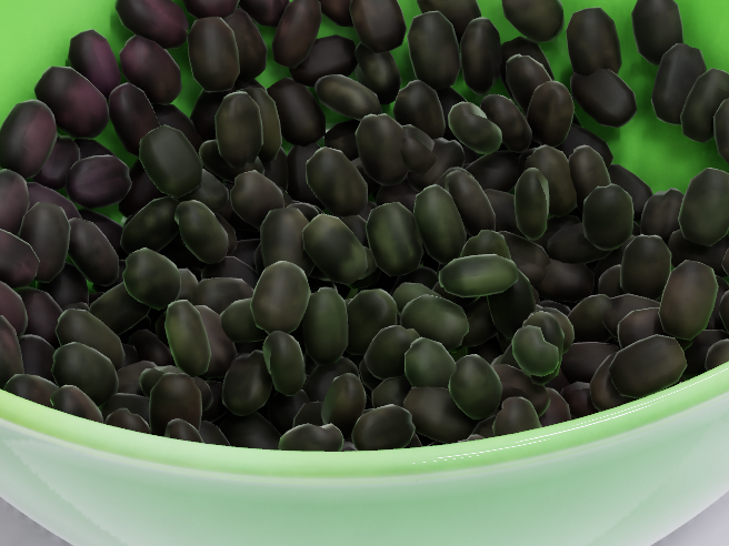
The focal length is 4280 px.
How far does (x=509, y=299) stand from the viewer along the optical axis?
0.558 metres

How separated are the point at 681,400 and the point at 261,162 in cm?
12.8

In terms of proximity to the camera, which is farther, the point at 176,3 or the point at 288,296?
the point at 176,3

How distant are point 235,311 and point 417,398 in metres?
0.028

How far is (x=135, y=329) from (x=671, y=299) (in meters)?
0.073

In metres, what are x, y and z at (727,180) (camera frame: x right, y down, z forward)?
(0.048, -0.012, 0.562)

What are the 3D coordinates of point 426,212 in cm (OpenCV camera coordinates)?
(0.8, -0.8, 56.7)

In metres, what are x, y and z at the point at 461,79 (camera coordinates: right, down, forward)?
(0.014, -0.027, 0.597)

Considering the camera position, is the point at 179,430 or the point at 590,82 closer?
the point at 179,430

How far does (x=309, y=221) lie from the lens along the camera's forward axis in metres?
0.582

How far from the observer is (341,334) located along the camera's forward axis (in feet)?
1.825

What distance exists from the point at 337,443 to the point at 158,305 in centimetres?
4.0

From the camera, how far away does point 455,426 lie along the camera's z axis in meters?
0.543

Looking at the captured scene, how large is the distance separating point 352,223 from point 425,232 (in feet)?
0.039

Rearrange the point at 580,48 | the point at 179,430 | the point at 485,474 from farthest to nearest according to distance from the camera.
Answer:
the point at 580,48 > the point at 179,430 > the point at 485,474

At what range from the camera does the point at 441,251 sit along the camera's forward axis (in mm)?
569

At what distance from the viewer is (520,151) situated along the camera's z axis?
58.2 centimetres

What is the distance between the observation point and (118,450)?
470 mm

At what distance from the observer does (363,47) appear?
59.3cm

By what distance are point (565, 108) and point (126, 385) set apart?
0.234 ft

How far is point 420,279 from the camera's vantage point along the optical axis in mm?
574

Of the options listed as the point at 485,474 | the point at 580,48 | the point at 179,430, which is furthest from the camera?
the point at 580,48
